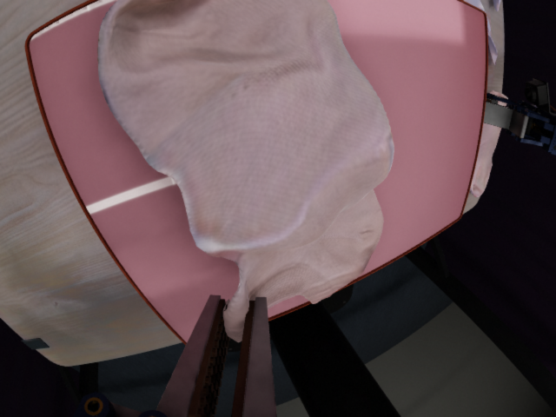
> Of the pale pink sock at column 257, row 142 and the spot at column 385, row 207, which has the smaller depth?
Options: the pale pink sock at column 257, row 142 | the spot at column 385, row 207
the pale pink sock at column 257, row 142
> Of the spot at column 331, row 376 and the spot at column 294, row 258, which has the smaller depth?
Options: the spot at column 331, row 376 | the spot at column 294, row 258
the spot at column 294, row 258
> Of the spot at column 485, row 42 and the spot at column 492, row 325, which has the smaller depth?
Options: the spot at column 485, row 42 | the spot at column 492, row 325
the spot at column 485, row 42
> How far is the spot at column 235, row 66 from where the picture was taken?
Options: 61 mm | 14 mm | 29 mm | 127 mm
61 mm
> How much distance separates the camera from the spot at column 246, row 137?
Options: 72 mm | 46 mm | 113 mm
72 mm
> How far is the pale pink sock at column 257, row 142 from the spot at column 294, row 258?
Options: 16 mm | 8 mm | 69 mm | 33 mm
69 mm
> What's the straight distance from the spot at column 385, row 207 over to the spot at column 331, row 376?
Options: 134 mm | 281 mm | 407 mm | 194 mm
407 mm
